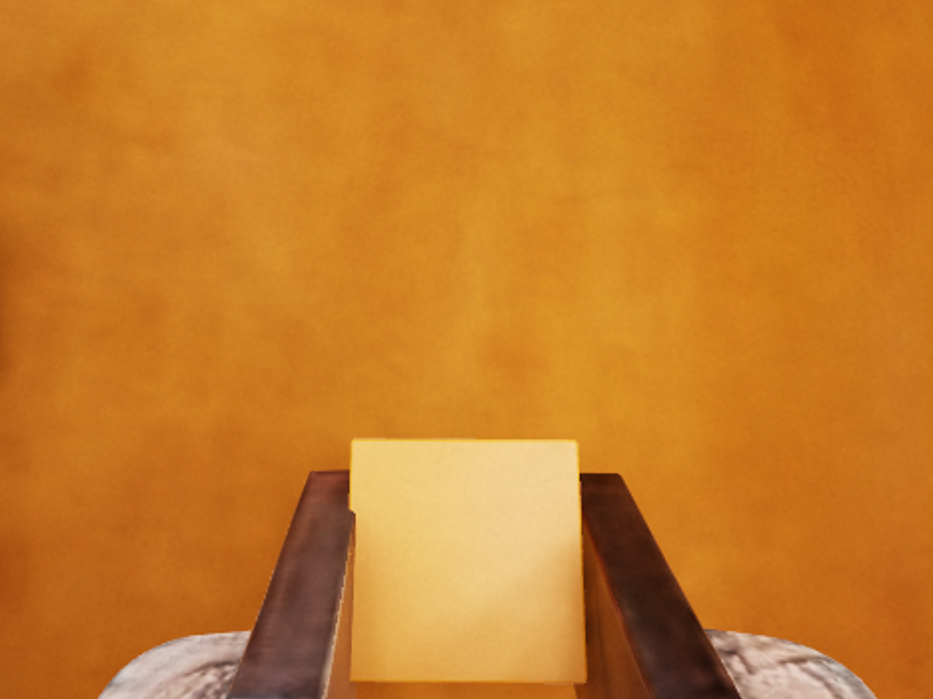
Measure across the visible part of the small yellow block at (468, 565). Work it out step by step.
Actual size ≈ 2.5 cm
Edge pixels: (468, 439), (468, 682)
Size in pixels = 682 - 439 = 243 px
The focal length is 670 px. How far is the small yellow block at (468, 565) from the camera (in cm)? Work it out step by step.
Depth = focal length · actual size / size in pixels = 670 · 2.5 / 243 = 6.9 cm
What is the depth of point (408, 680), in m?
0.069
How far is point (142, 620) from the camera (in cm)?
13.8
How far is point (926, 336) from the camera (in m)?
0.149
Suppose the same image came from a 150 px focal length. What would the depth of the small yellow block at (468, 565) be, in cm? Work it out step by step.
Depth = focal length · actual size / size in pixels = 150 · 2.5 / 243 = 1.5 cm
